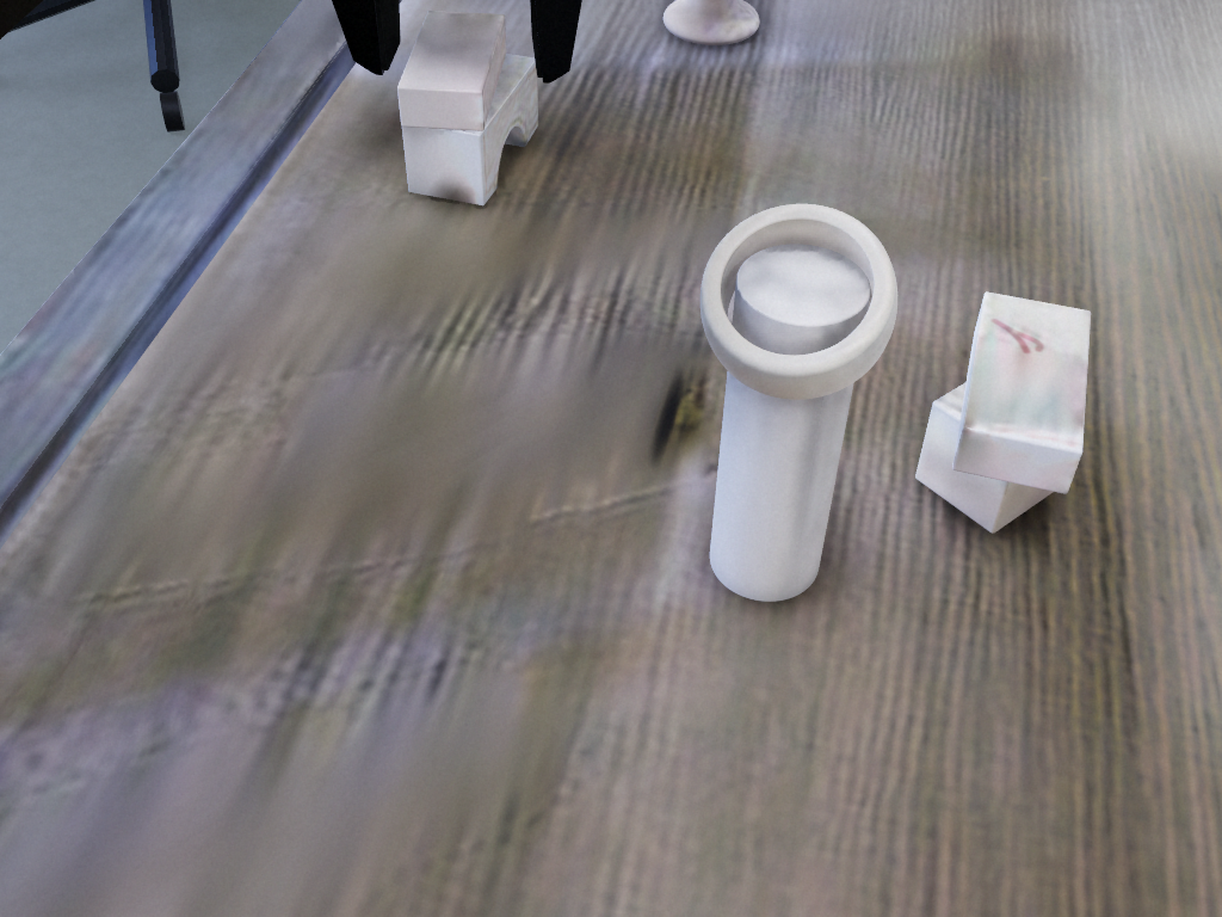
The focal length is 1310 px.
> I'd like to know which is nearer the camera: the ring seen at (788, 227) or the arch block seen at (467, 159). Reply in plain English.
The ring is closest.
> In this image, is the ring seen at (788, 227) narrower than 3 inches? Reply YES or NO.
YES
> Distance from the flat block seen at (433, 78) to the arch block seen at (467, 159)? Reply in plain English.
The distance is about 1 inch.
